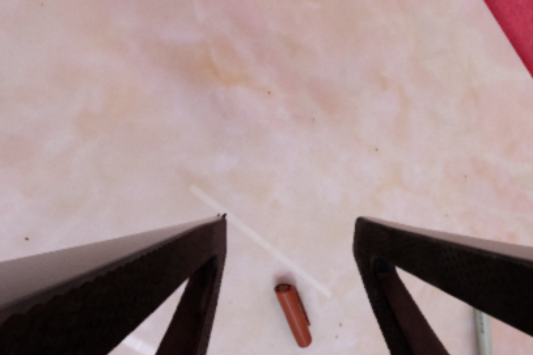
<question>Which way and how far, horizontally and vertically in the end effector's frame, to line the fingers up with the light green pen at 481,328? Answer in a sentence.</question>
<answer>In the tool frame, pointing the fingers straight at the light green pen at 481,328 calls for a shift of 7.3 inches to the right and 6.1 inches down.</answer>
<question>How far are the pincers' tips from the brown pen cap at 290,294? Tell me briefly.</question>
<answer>3.6 inches.</answer>
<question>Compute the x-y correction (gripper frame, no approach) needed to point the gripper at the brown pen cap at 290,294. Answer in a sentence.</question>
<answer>It's 0.2 inches to the right and 3.0 inches down in the gripper's frame.</answer>
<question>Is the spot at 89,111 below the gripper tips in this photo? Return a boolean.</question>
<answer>False.</answer>
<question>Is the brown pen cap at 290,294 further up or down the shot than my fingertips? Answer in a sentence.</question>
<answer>The brown pen cap at 290,294 is further down in the shot.</answer>
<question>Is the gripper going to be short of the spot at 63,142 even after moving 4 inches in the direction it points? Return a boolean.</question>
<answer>False</answer>
